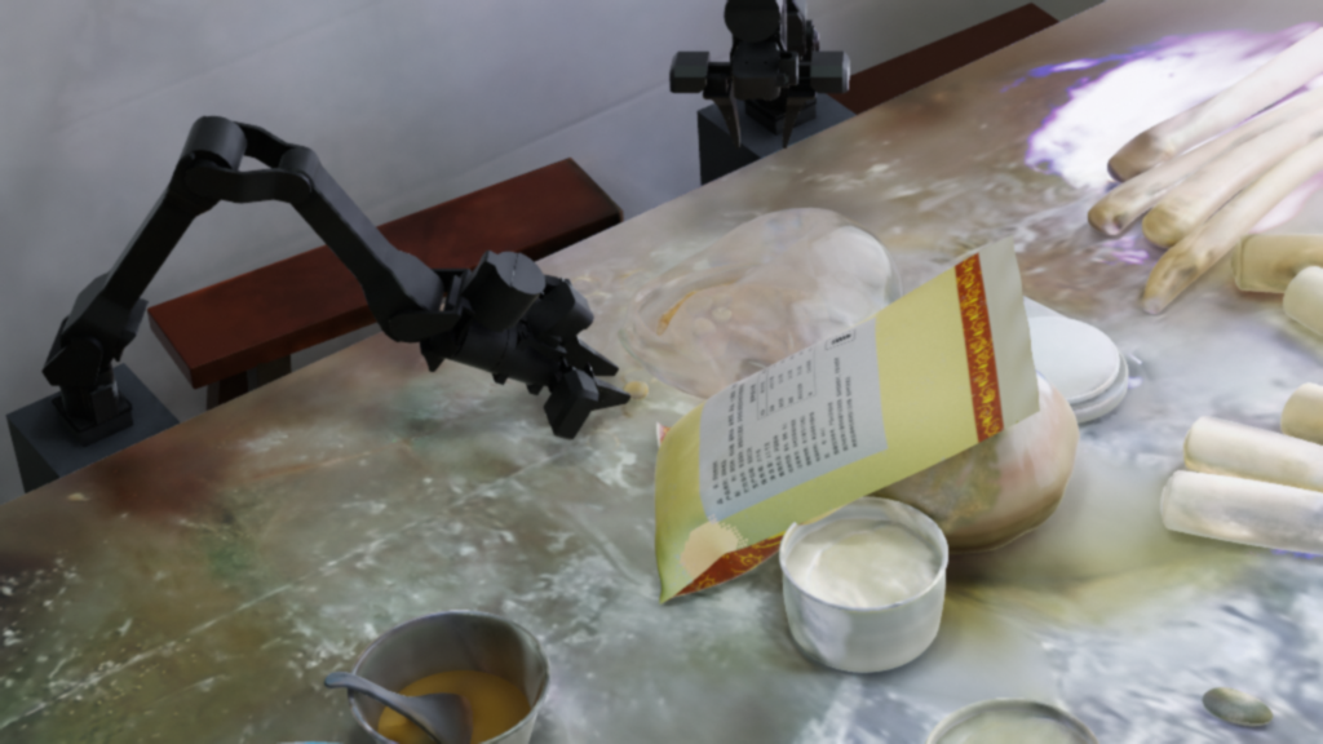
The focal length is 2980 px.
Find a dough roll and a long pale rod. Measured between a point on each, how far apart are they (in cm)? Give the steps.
Dough roll: at (1215, 514), depth ~ 285.5 cm
Long pale rod: at (1246, 89), depth ~ 343.0 cm
Gap in the image plane ~ 48.4 cm
Depth gap = 343.0 - 285.5 = 57.5 cm
Distance = sqrt(gap in the image plane**2 + depth gap**2) = sqrt(48.4**2 + 57.5**2) = 75.2 cm
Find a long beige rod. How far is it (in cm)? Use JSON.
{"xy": [1248, 211], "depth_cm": 326.1}
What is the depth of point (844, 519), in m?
2.840
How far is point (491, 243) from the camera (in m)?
3.640
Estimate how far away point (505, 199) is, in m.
3.711
